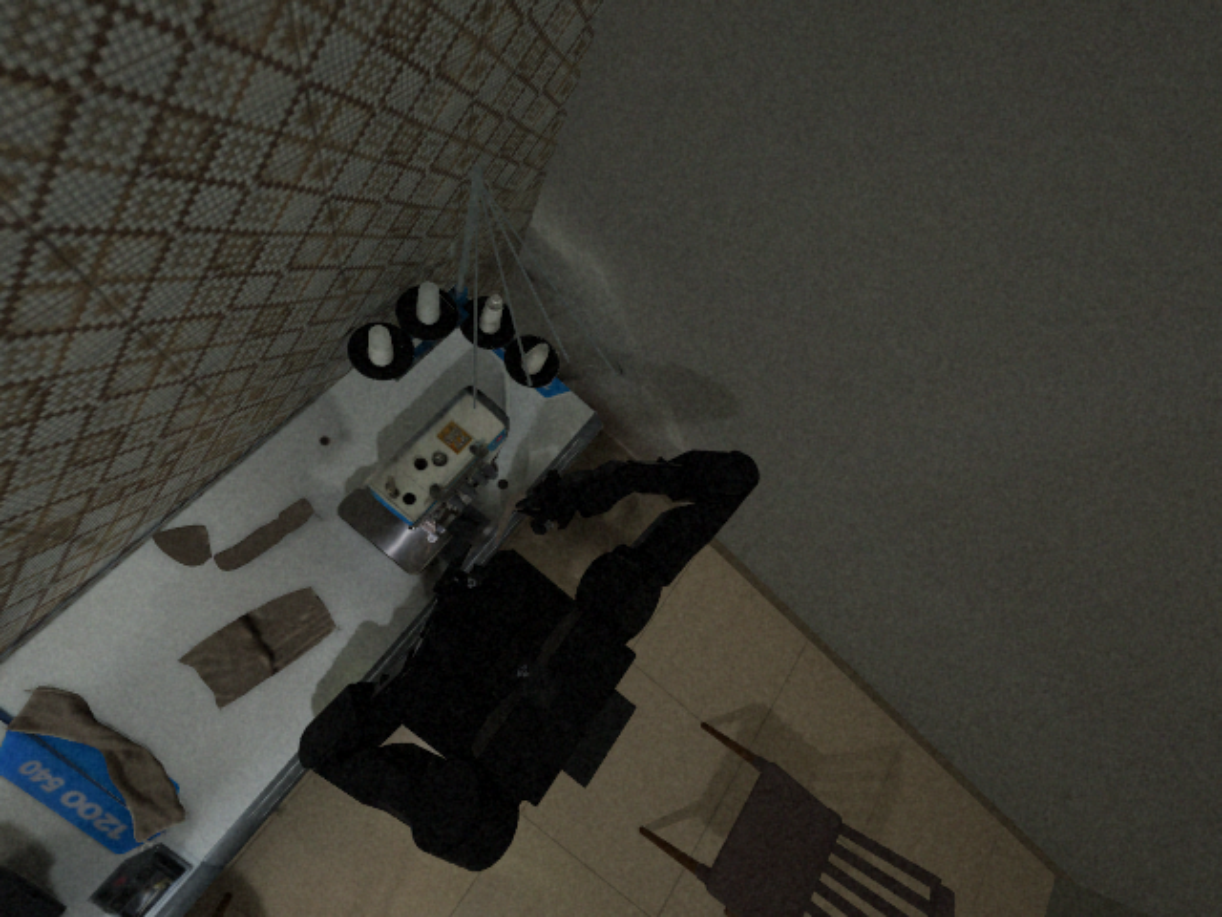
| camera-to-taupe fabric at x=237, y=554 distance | 116.9 centimeters |
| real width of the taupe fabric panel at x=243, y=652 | 13.8 centimeters |
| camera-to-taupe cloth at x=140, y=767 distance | 104.1 centimeters |
